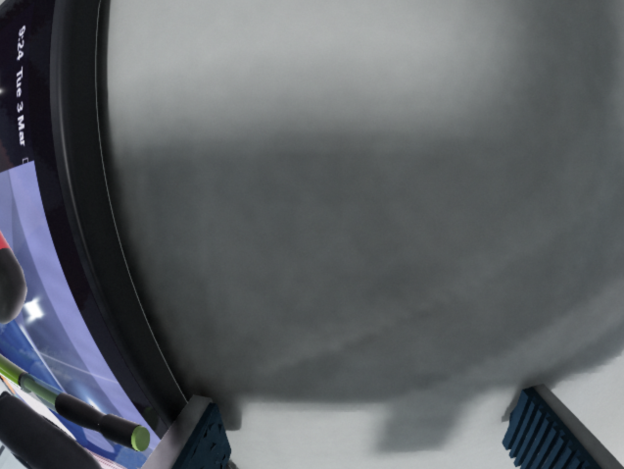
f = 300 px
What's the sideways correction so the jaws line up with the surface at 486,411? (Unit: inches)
right by 1.4 inches
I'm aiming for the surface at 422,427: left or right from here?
right
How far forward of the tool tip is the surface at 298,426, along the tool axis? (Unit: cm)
0.6 centimetres
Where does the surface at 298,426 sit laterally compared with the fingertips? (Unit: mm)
left by 23 millimetres
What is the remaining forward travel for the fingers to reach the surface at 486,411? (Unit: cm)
0.5 centimetres
